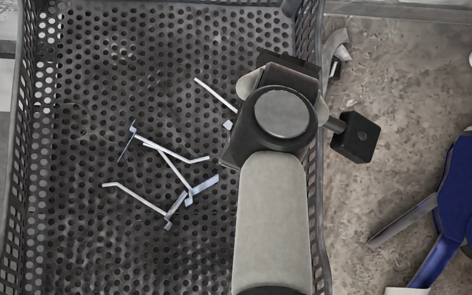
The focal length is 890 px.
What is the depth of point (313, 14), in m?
1.16
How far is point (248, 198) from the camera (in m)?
0.69
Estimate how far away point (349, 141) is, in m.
0.88
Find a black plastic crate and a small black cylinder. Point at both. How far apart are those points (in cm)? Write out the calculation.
Black plastic crate: pixel (283, 8), depth ≈ 129.2 cm
Small black cylinder: pixel (336, 67), depth ≈ 126.5 cm
Offset in the image plane ≈ 11.6 cm
Depth offset = 129.2 − 126.5 = 2.7 cm
Total distance = √(offset in the image plane² + depth offset²) = √(11.6² + 2.7²) = 11.9 cm
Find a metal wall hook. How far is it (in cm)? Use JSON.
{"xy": [158, 147], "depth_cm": 121.1}
